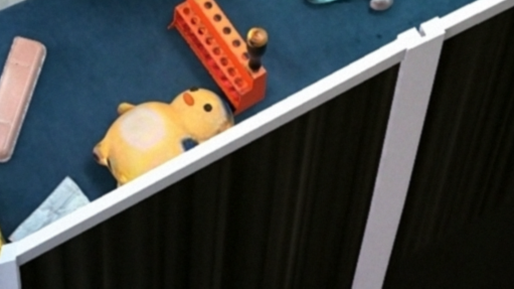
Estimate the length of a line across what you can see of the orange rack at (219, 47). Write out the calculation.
Real size ≈ 18.3 cm
Opposite edges: (182, 3), (256, 102)
Size in pixels = √((256 - 182)² + (102 - 3)²) = 124 px
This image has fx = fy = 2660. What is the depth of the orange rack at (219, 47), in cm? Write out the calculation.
Distance from the camera = focal length × real size / size in pixels = 2660 × 18.3 / 124 = 392.6 cm
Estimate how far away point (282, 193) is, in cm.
298.5
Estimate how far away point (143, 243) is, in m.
2.866
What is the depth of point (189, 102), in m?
3.834
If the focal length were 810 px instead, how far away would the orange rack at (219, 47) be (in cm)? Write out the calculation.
Distance from the camera = focal length × real size / size in pixels = 810 × 18.3 / 124 = 119.5 cm
